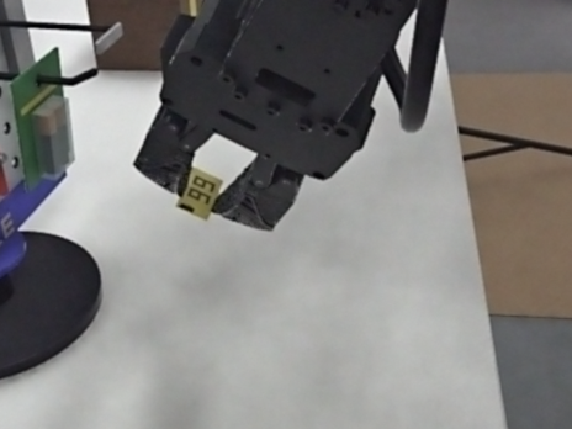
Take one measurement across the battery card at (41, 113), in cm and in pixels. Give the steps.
Actual size ≈ 7.1 cm
Edge pixels: (34, 63), (52, 179)
Apparent size = √((52 - 34)² + (179 - 63)²) = 117 px
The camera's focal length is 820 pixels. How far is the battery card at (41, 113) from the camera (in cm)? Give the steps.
Depth = focal length · actual size / apparent size = 820 · 7.1 / 117 = 49.8 cm
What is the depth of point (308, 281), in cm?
52.8
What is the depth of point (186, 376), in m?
0.468
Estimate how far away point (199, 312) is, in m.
0.514
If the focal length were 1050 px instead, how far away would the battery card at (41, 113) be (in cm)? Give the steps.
Depth = focal length · actual size / apparent size = 1050 · 7.1 / 117 = 63.7 cm
